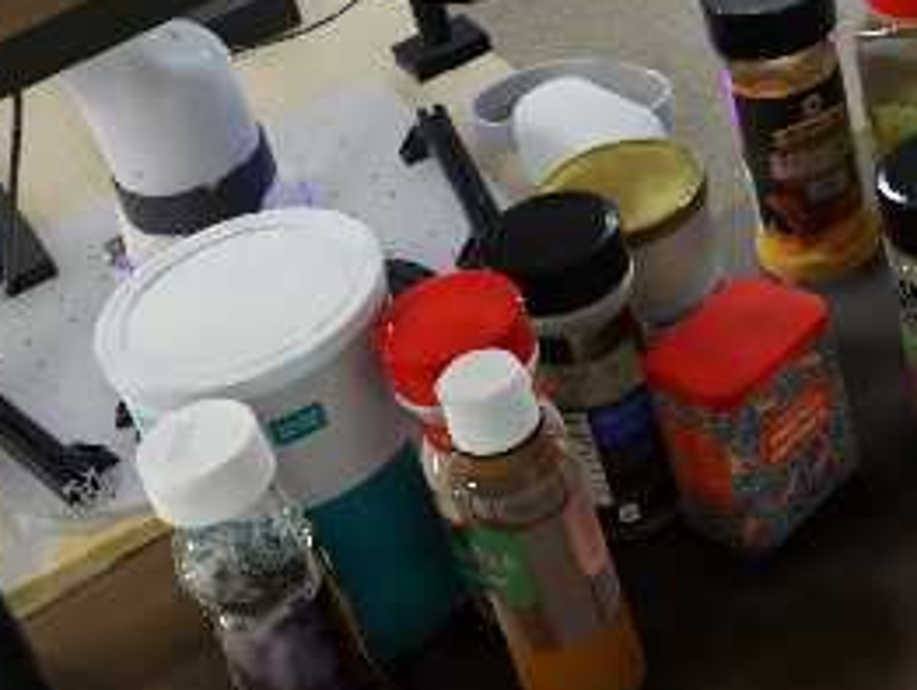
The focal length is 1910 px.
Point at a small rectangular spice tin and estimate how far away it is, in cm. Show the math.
Location: (792, 450)
Edge pixels: (675, 477), (850, 428)
Span in the image = √((850 - 675)² + (477 - 428)²) = 182 px
Actual span ≈ 6.9 cm
Distance from the camera = focal length · actual span / span in the image = 1910 · 6.9 / 182 = 72.4 cm
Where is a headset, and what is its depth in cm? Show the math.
Location: (568, 99)
Edge pixels: (479, 146), (664, 77)
Span in the image = √((664 - 479)² + (146 - 77)²) = 197 px
Actual span ≈ 17.6 cm
Distance from the camera = focal length · actual span / span in the image = 1910 · 17.6 / 197 = 170.6 cm
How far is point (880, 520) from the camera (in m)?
0.71
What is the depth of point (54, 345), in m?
1.56
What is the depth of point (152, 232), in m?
1.40
